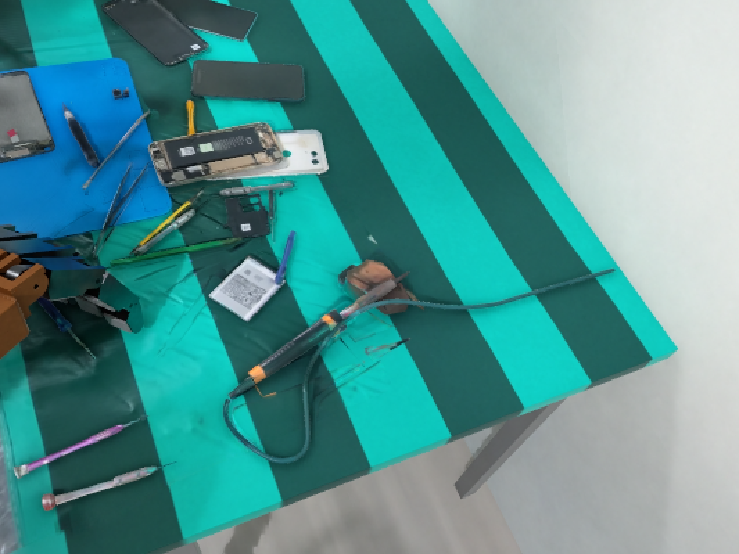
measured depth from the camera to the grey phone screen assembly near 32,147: 31.2 in.
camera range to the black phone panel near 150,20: 37.5 in.
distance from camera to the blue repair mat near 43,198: 29.9 in.
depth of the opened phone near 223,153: 32.3 in.
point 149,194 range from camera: 30.8 in.
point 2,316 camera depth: 19.1 in.
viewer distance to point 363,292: 28.2 in.
